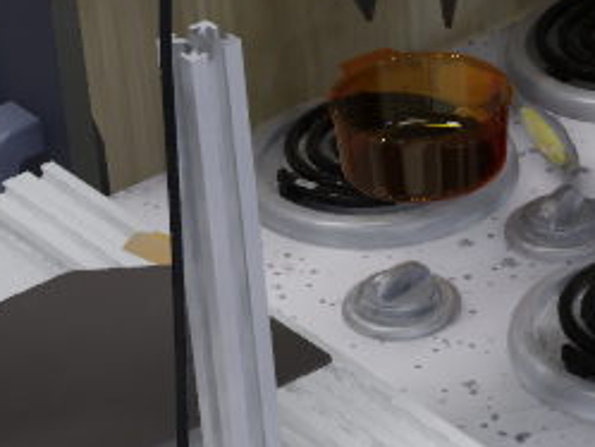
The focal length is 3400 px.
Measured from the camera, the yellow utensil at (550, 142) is 5.4 feet away.
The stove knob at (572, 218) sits 5.1 feet from the camera.
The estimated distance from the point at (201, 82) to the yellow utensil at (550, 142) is 1.9 feet.
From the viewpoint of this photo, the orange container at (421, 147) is 5.1 feet away.
